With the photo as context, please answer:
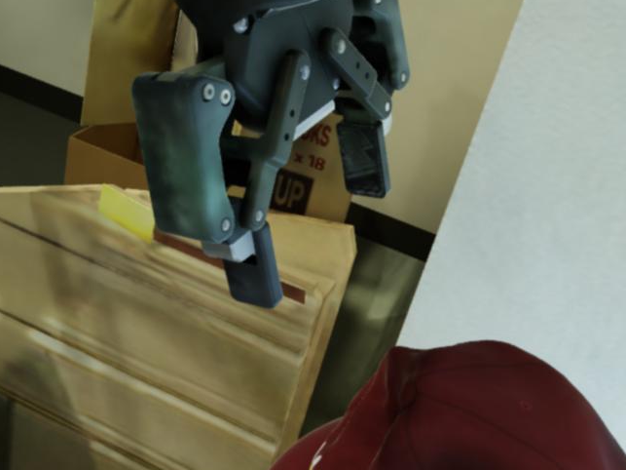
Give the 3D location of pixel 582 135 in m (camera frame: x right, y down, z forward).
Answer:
(0.175, -0.065, 0.544)

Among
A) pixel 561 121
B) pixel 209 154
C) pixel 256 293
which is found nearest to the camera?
pixel 209 154

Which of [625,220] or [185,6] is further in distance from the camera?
[625,220]

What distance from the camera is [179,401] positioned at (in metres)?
1.082

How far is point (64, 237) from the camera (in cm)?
103.5

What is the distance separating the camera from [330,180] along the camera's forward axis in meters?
1.030

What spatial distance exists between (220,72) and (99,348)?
2.877 feet

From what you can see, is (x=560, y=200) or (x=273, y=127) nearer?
(x=273, y=127)

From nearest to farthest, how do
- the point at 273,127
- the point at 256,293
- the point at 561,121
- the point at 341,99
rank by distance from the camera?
the point at 273,127 < the point at 256,293 < the point at 341,99 < the point at 561,121

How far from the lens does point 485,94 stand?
2.260m

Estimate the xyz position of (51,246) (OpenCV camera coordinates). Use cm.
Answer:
(-34.1, 1.4, 104.9)

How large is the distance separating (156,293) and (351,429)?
0.584 metres

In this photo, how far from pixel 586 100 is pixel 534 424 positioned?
0.235 metres

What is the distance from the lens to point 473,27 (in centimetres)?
219.6

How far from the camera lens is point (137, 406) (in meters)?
1.114

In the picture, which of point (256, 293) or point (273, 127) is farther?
point (256, 293)

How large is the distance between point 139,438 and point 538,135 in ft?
2.574

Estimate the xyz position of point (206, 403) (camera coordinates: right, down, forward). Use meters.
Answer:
(-0.138, 0.217, 1.066)

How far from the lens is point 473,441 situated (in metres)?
0.388

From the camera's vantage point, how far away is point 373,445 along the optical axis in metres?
0.472

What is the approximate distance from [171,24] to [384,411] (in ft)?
4.716

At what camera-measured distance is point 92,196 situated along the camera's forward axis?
99.2 centimetres

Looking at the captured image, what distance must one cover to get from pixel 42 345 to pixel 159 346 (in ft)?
0.640
